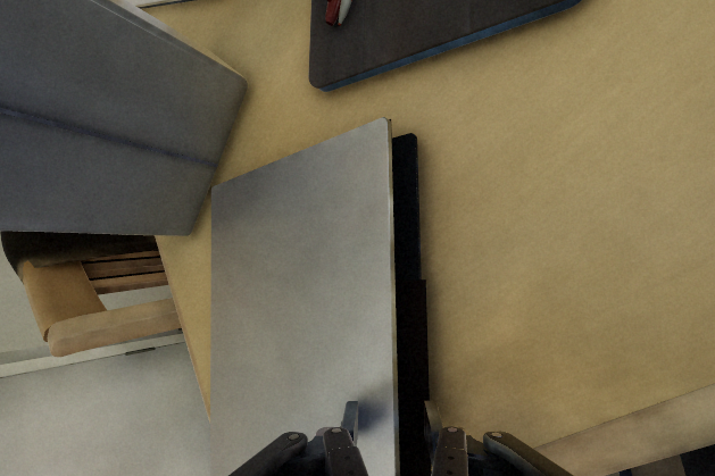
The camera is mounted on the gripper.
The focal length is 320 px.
Input: Am I, at my fingertips, closer than 63cm to the red pen at (333, 1)? (Y/N)
Output: Y
Input: Am I, at my fingertips, closer than 20cm to point (75, 305)? (Y/N)
Output: N
Input: Am I, at my fingertips, closer than 13cm to point (72, 224)? (Y/N)
Output: N
Input: Am I, at my fingertips, closer than 32cm to the wooden chair at (75, 311)? (Y/N)
Output: N
Input: Am I, at my fingertips, closer than 20cm to point (141, 64)? (Y/N)
Output: N
